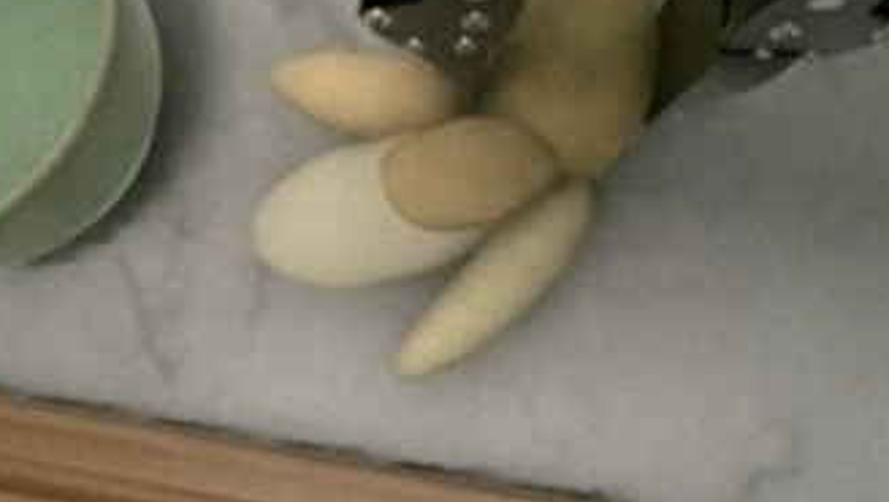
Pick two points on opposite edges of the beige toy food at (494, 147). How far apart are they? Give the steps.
Real size ~ 10.3 cm
Opposite edges: (268, 266), (655, 64)
Apparent size = sqrt((655 - 268)**2 + (266 - 64)**2) = 437 px
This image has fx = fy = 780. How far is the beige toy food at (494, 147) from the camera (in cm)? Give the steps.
Distance = focal length * real size / apparent size = 780 * 10.3 / 437 = 18.4 cm
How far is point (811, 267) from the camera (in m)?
0.212
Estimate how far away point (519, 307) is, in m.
0.186
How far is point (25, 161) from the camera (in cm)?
23.7
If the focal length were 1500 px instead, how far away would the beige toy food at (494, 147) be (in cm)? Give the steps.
Distance = focal length * real size / apparent size = 1500 * 10.3 / 437 = 35.4 cm
